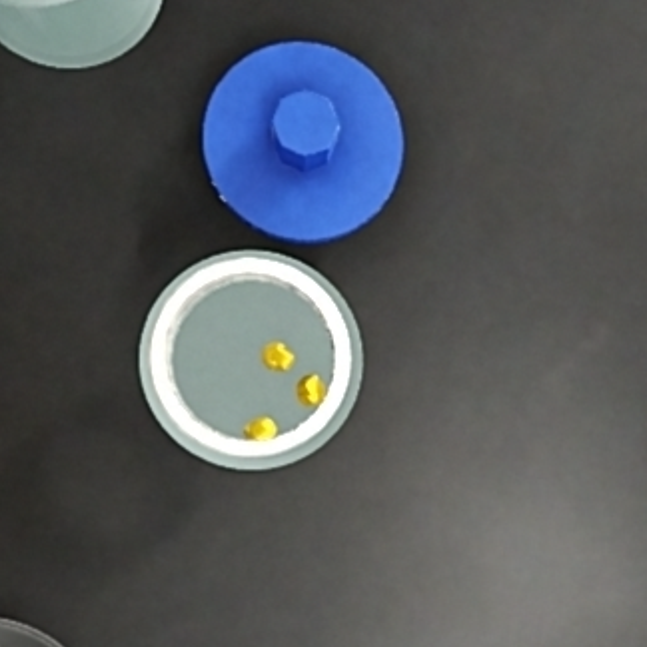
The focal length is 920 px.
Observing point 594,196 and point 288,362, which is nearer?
point 288,362

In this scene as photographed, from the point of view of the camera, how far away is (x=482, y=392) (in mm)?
281

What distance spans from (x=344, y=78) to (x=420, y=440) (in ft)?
0.348

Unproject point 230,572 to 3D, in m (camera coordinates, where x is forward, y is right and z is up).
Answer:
(0.274, -0.027, -0.074)

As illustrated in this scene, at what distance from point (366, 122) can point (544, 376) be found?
9.3cm

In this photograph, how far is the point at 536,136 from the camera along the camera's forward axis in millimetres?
288

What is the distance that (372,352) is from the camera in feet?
0.921

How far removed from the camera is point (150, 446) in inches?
10.88

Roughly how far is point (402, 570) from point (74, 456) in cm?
10.2

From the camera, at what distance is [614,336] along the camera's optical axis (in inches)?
11.17

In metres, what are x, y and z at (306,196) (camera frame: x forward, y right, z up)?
(0.258, -0.004, 0.034)

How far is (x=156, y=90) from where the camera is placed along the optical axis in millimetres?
285

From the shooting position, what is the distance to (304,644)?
0.273 meters

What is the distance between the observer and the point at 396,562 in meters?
0.276

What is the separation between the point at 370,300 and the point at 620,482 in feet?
0.318

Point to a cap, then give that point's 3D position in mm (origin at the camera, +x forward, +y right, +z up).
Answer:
(284, 172), at (259, -10, 40)

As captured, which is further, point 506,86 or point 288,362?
point 506,86
